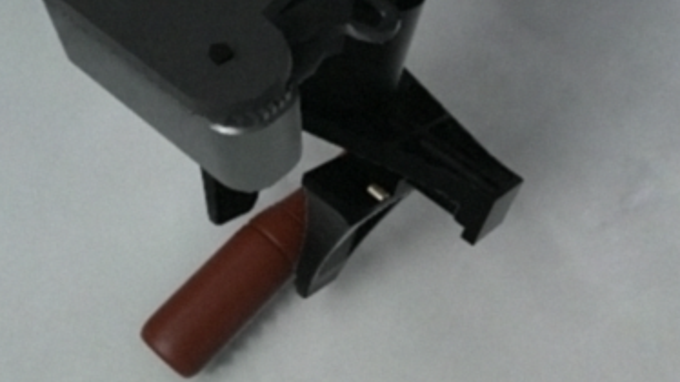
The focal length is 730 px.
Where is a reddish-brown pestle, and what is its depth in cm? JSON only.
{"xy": [239, 275], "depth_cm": 29.7}
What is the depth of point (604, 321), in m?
0.290
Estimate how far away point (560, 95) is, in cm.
34.5
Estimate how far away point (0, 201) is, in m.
0.381
